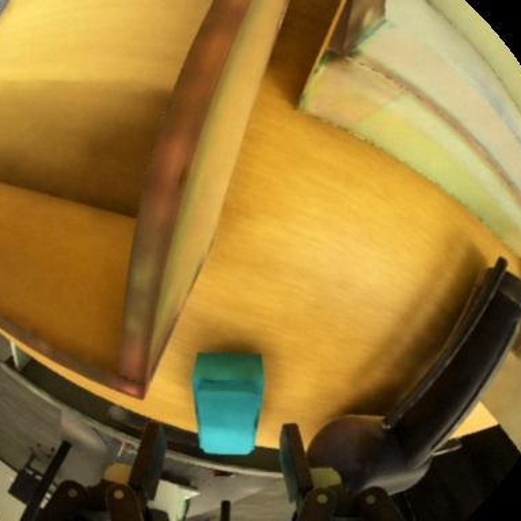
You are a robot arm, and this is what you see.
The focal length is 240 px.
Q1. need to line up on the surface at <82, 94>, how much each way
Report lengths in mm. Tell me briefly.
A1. Roughly 63 mm to the left and 163 mm up.

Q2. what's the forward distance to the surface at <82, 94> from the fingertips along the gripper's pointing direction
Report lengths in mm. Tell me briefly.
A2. 17 mm more.

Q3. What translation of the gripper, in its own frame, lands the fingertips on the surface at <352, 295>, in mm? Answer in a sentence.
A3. It's 62 mm to the right, 67 mm up and 19 mm forward.

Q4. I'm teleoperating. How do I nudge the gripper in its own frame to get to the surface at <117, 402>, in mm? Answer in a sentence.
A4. Go 71 mm to the left, 16 mm down and 24 mm forward.

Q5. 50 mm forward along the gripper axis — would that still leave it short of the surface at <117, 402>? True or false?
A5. False.

